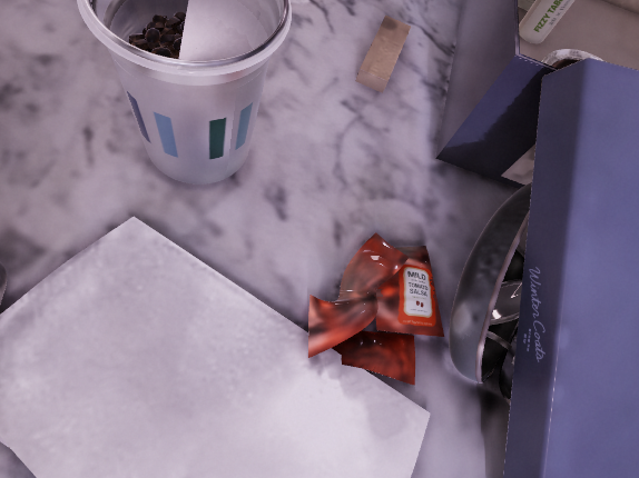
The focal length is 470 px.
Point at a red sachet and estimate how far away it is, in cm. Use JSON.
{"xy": [409, 315], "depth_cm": 29.7}
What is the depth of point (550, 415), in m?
0.231
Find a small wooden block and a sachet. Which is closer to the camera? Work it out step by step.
Small wooden block: at (382, 48), depth ≈ 39.6 cm
Sachet: at (365, 271), depth ≈ 30.4 cm
Depths: 30.4 < 39.6
Closer to the camera: sachet
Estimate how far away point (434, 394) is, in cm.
28.8
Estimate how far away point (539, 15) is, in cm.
44.0
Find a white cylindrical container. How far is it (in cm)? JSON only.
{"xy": [554, 3], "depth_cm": 42.6}
